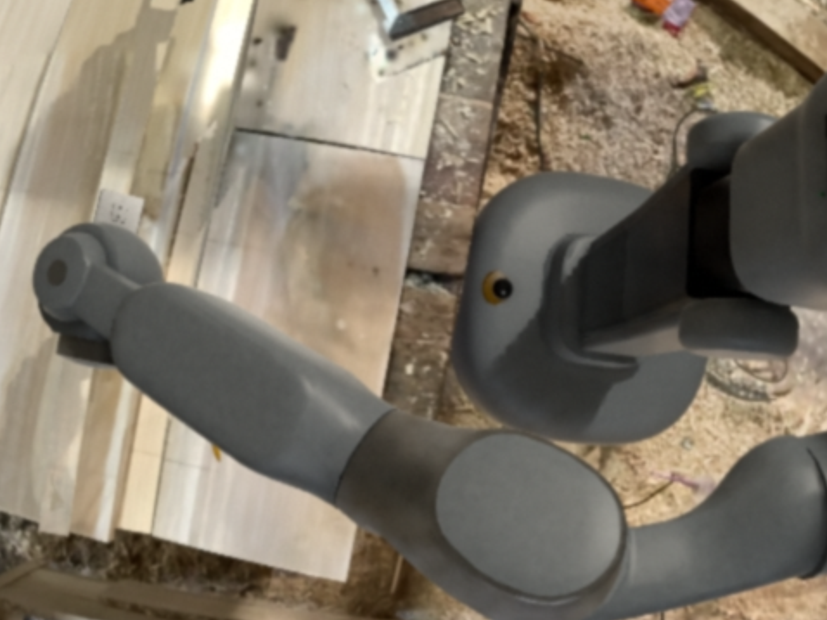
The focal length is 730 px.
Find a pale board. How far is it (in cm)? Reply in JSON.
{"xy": [334, 94], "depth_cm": 88.2}
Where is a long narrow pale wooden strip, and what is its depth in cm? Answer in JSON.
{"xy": [121, 174], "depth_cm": 79.2}
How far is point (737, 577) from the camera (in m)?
0.354
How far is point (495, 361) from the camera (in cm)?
137.2
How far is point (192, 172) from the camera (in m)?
0.870
